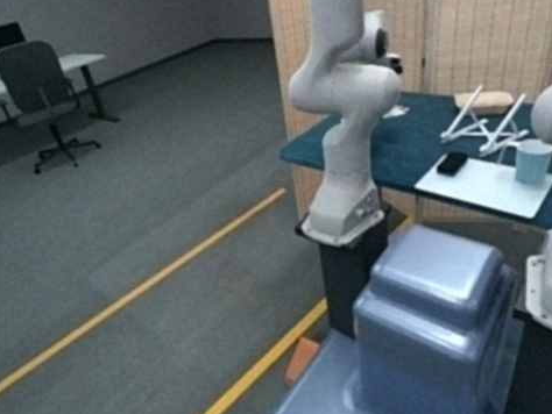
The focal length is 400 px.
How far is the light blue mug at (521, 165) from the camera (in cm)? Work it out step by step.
Real size: about 11.4 cm
Edge pixels: (517, 181), (530, 139)
Size in pixels = sqrt((530 - 517)^2 + (181 - 139)^2) = 44 px
Depth = focal length * real size / size in pixels = 400 * 11.4 / 44 = 103.6 cm
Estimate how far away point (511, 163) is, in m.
1.150
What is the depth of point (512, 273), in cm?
88.6
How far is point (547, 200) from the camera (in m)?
0.986
